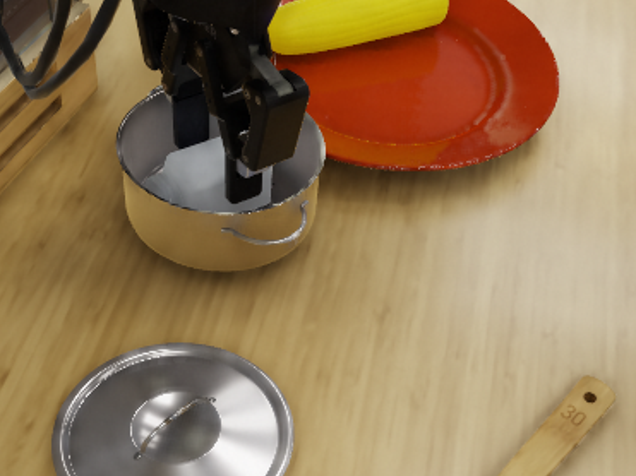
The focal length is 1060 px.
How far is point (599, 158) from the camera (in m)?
0.772
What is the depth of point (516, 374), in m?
0.626
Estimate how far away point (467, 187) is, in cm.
72.6
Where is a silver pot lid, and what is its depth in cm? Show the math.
Position in the image: (216, 428)
Endpoints: (51, 440), (294, 440)
Apparent size = 294 - 51 = 243 px
Real size ≈ 12.2 cm
Distance = focal length * real size / apparent size = 1060 * 12.2 / 243 = 53.2 cm
